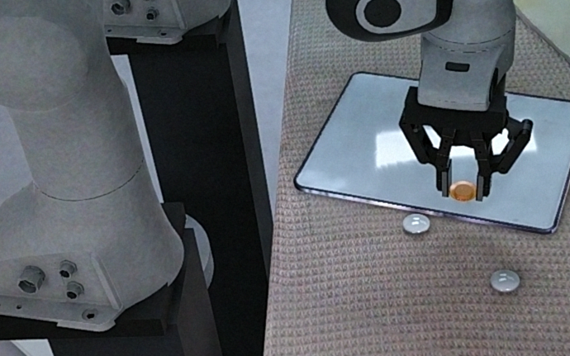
From the lens, the surface at (304, 111) is about 1.4m away.
The surface at (7, 199) lies at roughly 1.2m from the camera.
Seen from the camera, the surface at (164, 230) lies at a depth of 1.1m.
